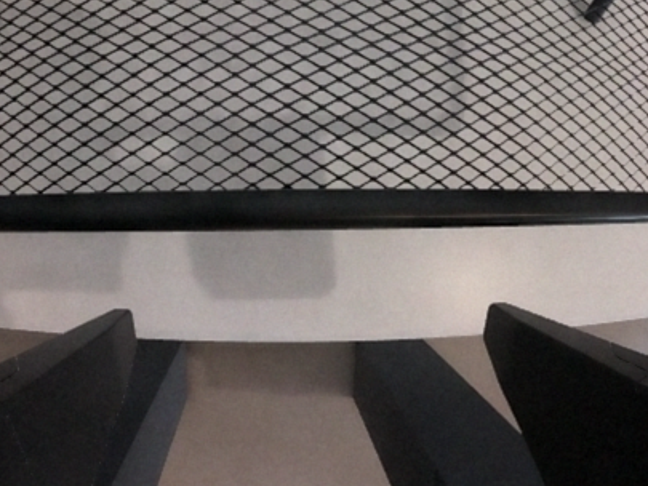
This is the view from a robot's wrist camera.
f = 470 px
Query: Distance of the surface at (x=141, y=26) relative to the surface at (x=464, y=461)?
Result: approx. 54.3 cm
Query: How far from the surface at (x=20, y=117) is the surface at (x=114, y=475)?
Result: approx. 42.7 cm
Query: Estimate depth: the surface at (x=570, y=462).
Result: approx. 7.6 cm
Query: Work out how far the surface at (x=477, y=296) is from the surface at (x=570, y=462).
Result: approx. 12.4 cm
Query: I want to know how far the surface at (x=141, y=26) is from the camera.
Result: approx. 16.5 cm
